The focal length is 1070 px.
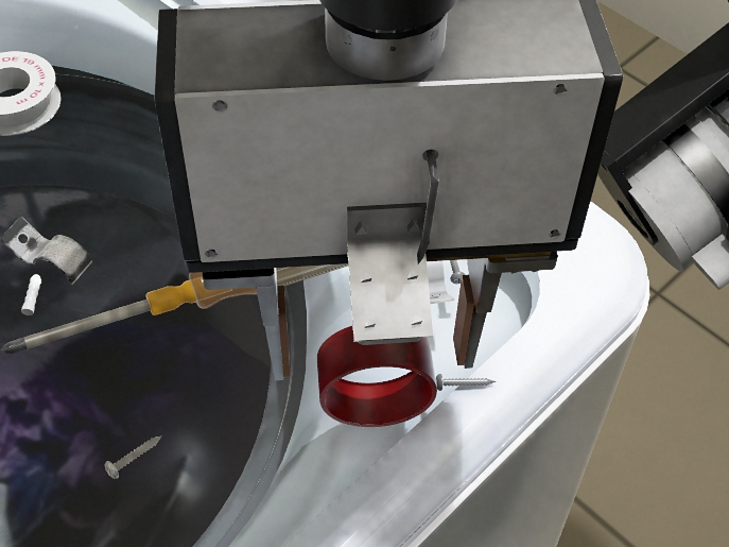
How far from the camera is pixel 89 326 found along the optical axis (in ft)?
1.673

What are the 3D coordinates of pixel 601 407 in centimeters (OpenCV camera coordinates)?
(13.5, 7.6, 61.1)

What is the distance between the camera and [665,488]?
1.484 metres

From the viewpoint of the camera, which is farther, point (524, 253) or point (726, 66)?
point (726, 66)

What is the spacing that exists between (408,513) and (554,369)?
107 mm

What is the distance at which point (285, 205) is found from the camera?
35.6cm

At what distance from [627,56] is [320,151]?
69.64 inches

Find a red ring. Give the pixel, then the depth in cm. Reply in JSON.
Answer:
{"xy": [402, 408], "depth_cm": 49.3}

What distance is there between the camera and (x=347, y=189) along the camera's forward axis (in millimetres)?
353

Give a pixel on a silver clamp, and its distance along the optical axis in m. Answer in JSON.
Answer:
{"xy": [68, 252], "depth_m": 0.538}

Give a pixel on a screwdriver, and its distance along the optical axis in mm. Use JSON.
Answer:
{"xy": [203, 296], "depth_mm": 518}

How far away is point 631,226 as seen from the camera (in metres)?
1.756

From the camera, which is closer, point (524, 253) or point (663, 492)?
point (524, 253)

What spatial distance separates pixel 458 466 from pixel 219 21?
0.243 metres

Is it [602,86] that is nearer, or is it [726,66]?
[602,86]

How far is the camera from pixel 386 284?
36.8 centimetres

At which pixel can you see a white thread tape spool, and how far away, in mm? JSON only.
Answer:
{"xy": [28, 112], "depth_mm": 605}

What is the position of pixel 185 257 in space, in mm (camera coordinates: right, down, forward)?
(-63, -6, 372)

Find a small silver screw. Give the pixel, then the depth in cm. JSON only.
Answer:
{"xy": [113, 474], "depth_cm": 46.8}

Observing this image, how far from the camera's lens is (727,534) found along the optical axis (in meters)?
1.443

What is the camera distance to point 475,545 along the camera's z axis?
0.574 m

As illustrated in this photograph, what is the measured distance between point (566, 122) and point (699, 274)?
1440 millimetres

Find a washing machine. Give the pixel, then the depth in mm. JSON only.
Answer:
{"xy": [534, 509], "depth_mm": 637}
